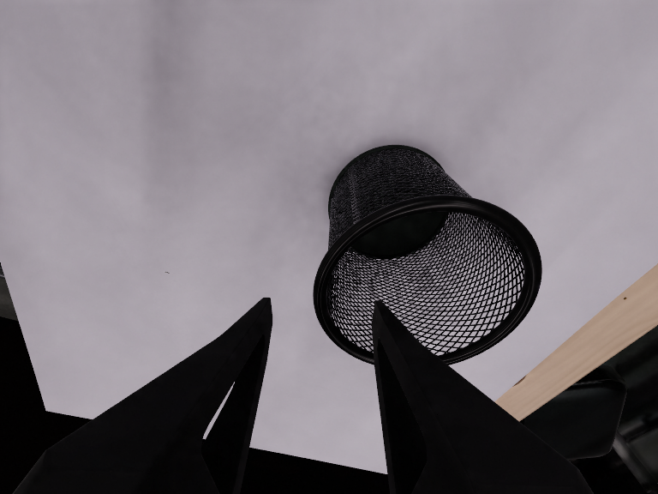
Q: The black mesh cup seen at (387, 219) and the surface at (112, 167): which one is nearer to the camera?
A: black mesh cup seen at (387, 219)
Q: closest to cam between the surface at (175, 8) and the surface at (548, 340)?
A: surface at (175, 8)
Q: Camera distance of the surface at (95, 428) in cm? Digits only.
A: 5.0
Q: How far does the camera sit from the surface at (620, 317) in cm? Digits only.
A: 28.1
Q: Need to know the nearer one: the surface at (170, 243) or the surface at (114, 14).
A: surface at (114, 14)
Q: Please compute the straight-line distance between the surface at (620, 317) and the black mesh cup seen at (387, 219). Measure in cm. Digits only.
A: 34.0
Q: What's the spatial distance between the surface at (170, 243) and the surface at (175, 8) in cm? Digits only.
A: 15.0
